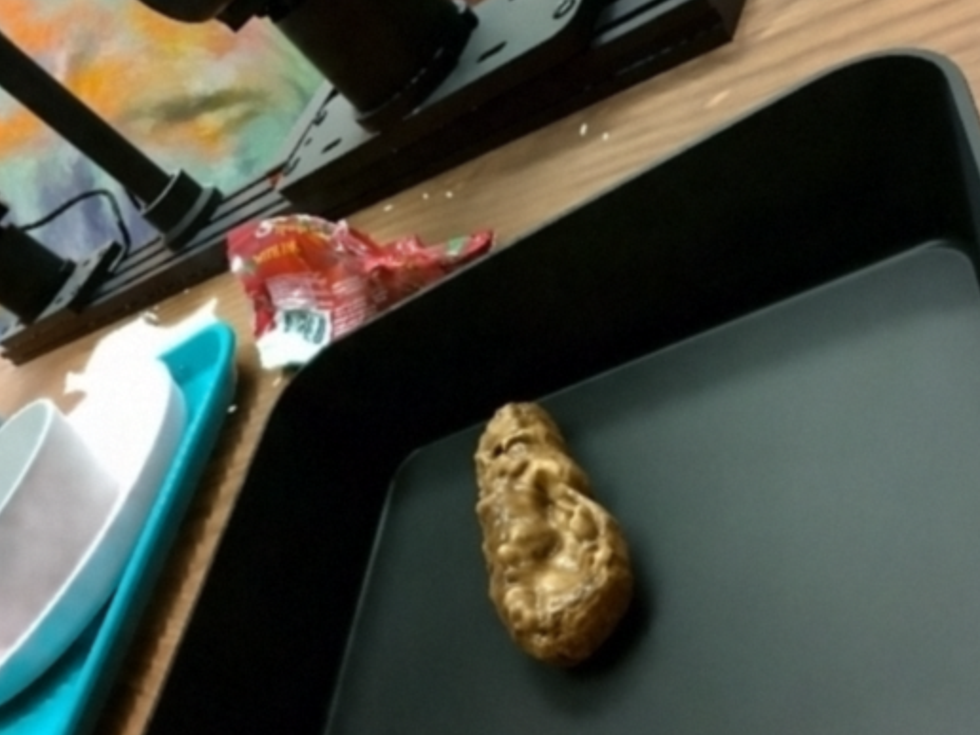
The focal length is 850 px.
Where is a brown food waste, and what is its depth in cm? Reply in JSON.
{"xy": [551, 612], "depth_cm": 16.4}
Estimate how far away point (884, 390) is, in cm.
16.4
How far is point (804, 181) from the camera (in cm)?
17.5
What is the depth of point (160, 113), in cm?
141.8
